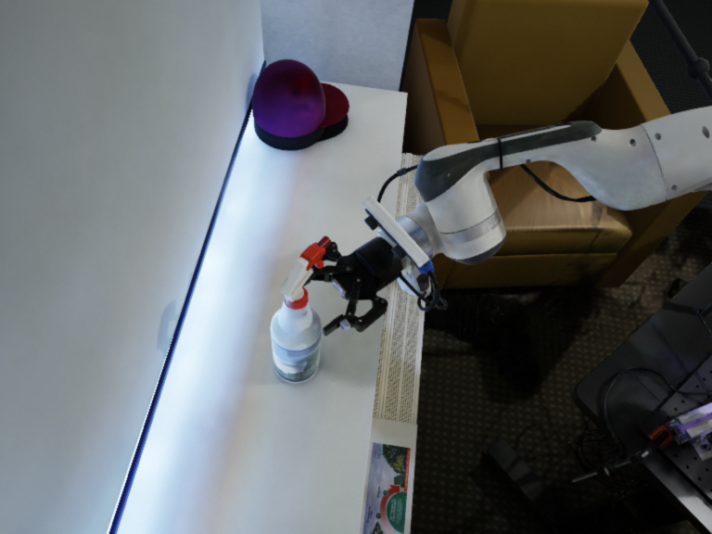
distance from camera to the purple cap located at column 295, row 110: 48.5 inches.
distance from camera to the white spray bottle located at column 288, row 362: 36.4 inches.
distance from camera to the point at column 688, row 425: 40.2 inches.
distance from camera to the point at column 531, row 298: 81.6 inches.
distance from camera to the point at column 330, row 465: 36.7 inches.
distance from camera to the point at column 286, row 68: 48.3 inches.
